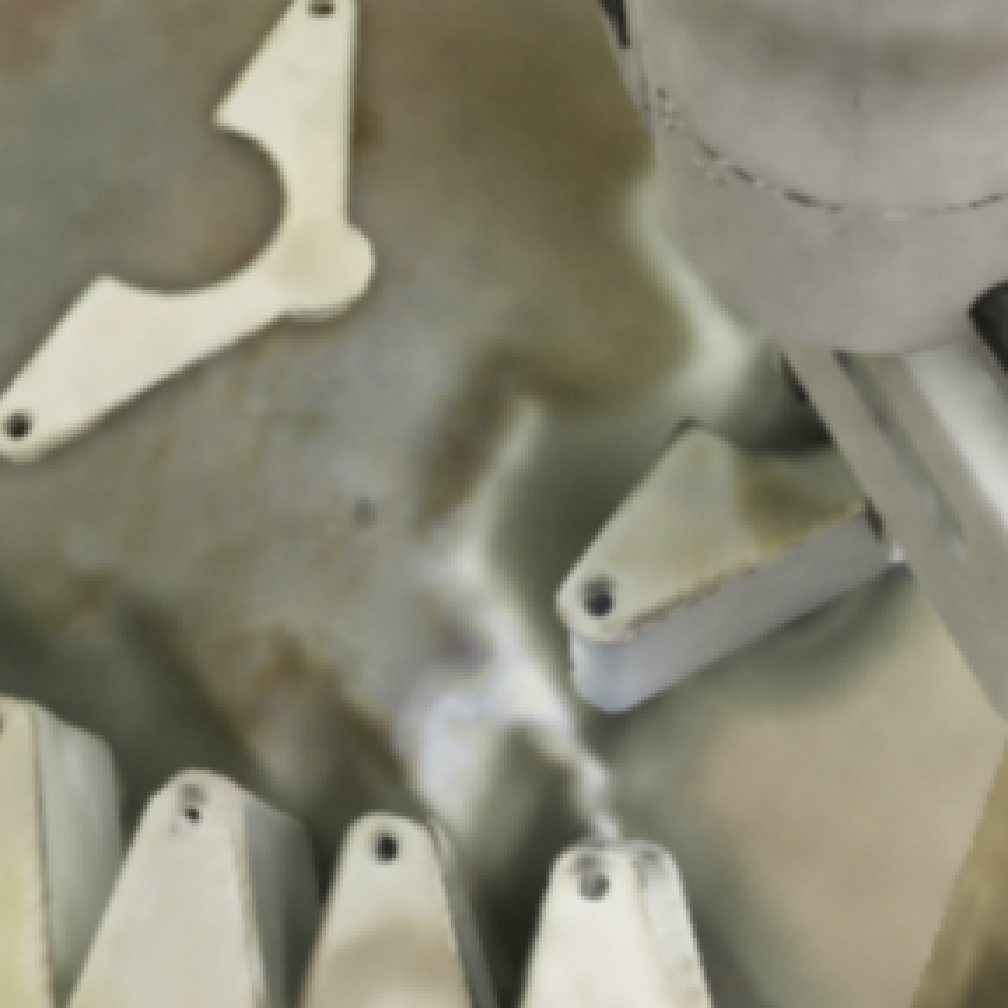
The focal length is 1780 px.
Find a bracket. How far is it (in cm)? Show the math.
Location: (733, 519)
Opposite edges: (570, 572), (814, 444)
Size in pixels = sqrt((814 - 570)**2 + (572 - 444)**2) = 276 px
True size ~ 7.3 cm
Distance from the camera = focal length * true size / size in pixels = 1780 * 7.3 / 276 = 47.1 cm
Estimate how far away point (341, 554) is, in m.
0.541
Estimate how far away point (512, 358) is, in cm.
56.6
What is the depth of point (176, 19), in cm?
62.3
